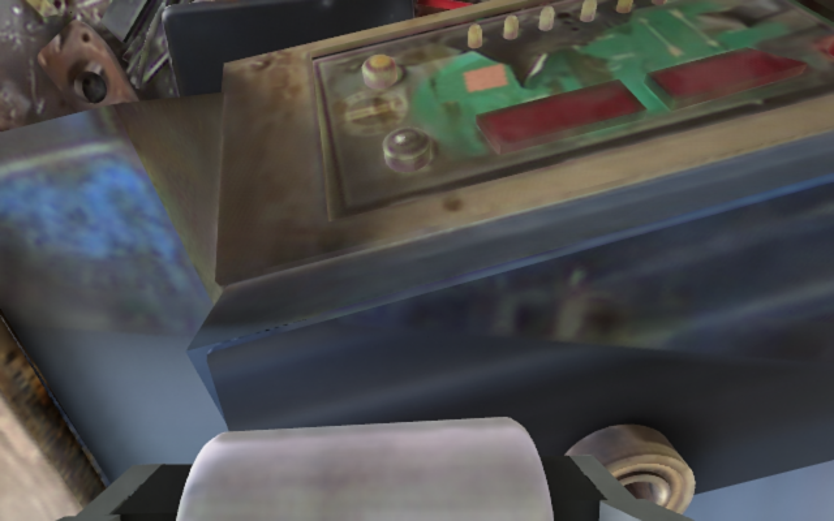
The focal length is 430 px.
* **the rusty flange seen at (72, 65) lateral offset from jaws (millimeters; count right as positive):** -202
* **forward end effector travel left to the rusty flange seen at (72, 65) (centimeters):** 23
